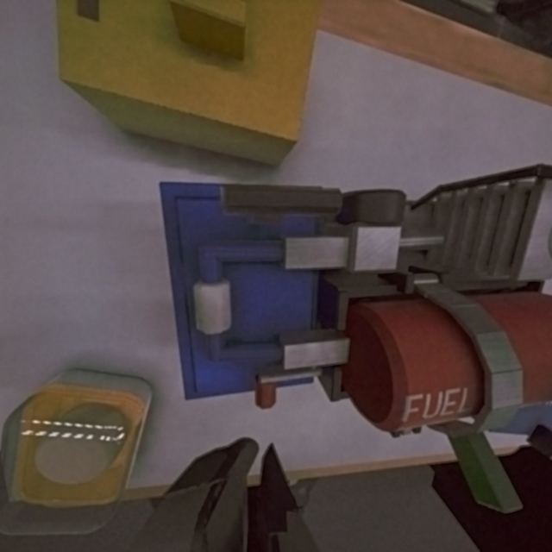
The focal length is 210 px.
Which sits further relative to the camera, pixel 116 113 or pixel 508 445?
pixel 508 445

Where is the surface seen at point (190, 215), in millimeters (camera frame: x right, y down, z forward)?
(-47, -33, 116)

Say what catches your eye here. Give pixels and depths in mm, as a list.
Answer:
- blue u-shaped tube [213,296]: 109 mm
- soap dish [121,391]: 203 mm

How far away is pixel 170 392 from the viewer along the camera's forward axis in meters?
0.239

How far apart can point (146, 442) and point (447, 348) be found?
0.317 metres

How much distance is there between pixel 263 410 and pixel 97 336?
0.202 meters

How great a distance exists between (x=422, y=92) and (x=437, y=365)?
0.862 ft

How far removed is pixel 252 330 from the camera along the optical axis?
0.139 meters

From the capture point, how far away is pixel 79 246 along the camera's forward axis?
0.191 m

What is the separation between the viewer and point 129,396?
0.201m

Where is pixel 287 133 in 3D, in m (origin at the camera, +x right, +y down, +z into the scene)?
(0.008, -0.094, 0.141)

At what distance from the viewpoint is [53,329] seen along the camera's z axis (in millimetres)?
202

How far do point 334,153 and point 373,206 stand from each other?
13.8 centimetres

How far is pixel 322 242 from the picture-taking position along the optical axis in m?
0.110

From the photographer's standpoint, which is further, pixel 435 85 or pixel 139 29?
pixel 435 85

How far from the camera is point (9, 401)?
0.691ft

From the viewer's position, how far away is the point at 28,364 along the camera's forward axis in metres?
0.206

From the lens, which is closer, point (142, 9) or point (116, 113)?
point (142, 9)
